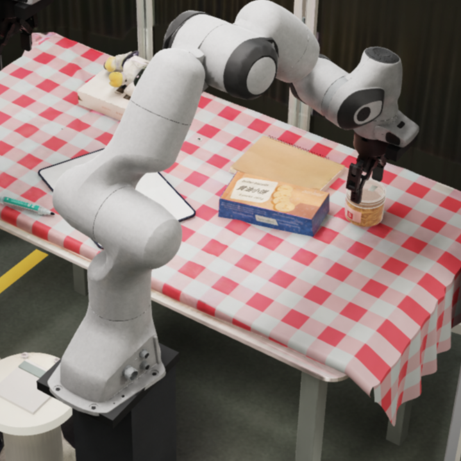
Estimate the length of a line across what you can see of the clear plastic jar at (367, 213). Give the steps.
Physical size ~ 7.9 cm
Edges: (344, 211), (382, 215)
Size in pixels = sqrt((382 - 344)**2 + (215 - 211)**2) = 38 px
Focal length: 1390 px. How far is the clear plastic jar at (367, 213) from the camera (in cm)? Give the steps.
Depth = focal length * physical size / size in pixels = 1390 * 7.9 / 38 = 289.0 cm
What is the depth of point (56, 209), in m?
2.380
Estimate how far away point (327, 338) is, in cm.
264.3
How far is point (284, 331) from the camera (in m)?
2.652
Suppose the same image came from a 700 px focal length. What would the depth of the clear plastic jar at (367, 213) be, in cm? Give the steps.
Depth = focal length * physical size / size in pixels = 700 * 7.9 / 38 = 145.5 cm
